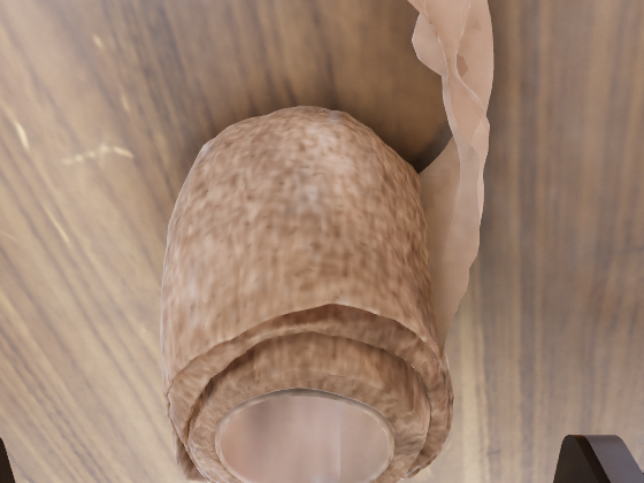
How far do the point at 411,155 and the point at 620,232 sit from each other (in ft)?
0.222

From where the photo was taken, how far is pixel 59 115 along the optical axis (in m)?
0.165

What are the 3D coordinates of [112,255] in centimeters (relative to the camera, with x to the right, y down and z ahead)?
(-6.4, 0.4, 19.3)

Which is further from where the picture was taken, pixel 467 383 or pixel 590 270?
pixel 467 383

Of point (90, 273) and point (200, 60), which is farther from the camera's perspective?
point (90, 273)

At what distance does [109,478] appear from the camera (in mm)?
268

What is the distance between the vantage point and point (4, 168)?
175 millimetres

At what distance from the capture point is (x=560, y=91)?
0.521ft

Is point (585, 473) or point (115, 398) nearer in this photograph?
point (585, 473)

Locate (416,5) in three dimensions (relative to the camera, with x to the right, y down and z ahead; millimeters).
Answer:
(14, -34, 94)

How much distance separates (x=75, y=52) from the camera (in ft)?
0.509

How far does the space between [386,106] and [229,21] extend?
0.143 feet

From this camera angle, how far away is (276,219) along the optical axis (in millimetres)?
120

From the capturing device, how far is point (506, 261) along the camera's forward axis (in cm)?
19.2

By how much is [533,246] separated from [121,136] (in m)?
0.121

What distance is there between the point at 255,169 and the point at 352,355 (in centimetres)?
4.6

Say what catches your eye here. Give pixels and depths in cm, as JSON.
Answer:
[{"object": "brown wrap roll", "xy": [321, 374], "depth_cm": 10.5}]

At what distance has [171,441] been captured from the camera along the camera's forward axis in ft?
0.821
